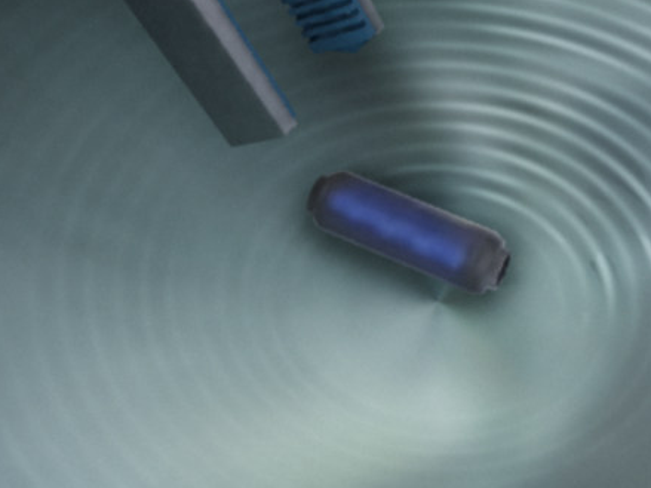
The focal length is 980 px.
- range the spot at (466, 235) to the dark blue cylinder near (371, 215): 0.031 metres
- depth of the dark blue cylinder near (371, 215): 0.313 metres
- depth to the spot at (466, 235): 0.305 metres
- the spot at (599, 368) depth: 0.288 metres
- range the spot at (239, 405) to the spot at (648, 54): 0.188 metres
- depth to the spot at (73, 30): 0.330 metres
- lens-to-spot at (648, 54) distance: 0.338 metres
